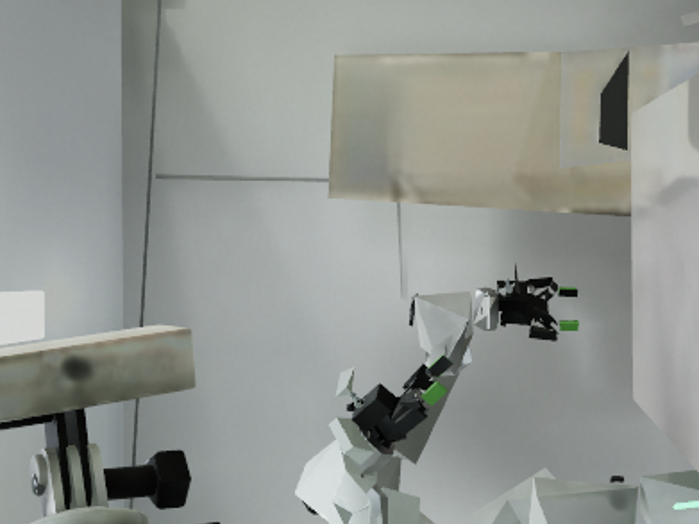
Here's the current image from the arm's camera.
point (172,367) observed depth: 45.6 cm.
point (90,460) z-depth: 45.9 cm.
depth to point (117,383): 44.8 cm.
